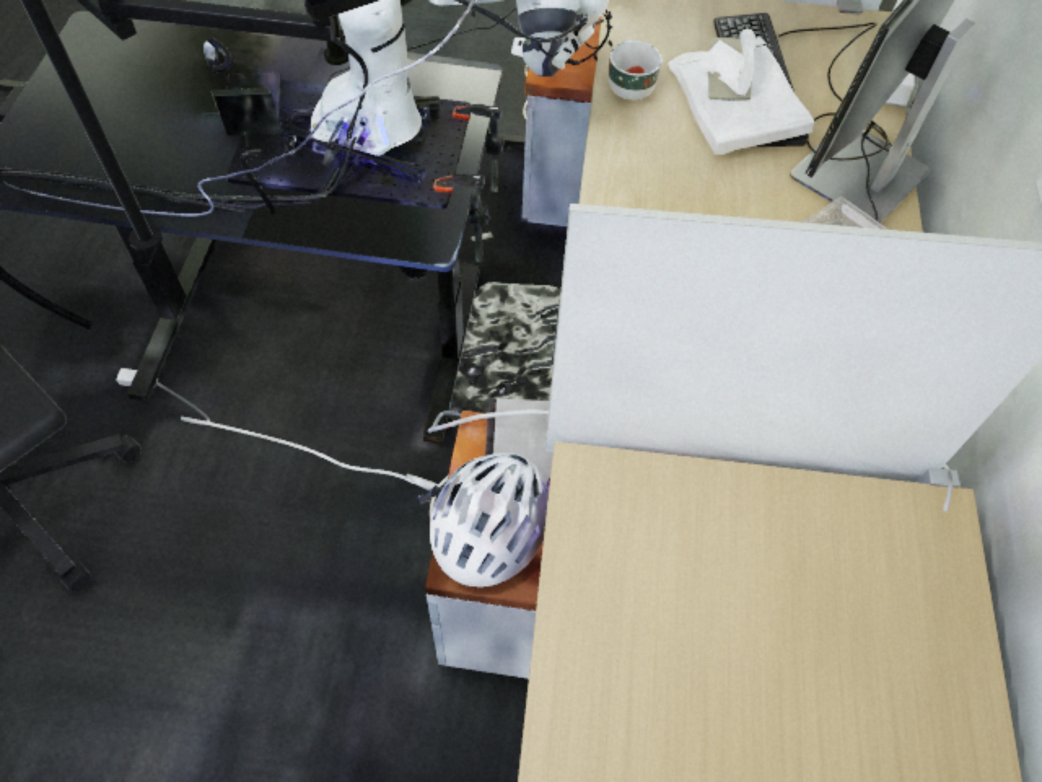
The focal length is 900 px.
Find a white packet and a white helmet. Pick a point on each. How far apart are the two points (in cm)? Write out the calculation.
White packet: at (722, 103), depth ~ 205.4 cm
White helmet: at (474, 536), depth ~ 157.9 cm
Difference in the image plane ~ 105.9 cm
Depth difference = 205.4 - 157.9 = 47.5 cm
Distance = sqrt(difference in the image plane**2 + depth difference**2) = sqrt(105.9**2 + 47.5**2) = 116.1 cm
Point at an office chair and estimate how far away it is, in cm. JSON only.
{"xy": [31, 401], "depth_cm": 193.6}
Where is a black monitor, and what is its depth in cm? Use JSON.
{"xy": [935, 48], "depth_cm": 167.7}
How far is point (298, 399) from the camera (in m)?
2.481
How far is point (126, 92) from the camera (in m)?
1.965
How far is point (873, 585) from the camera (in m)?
1.481
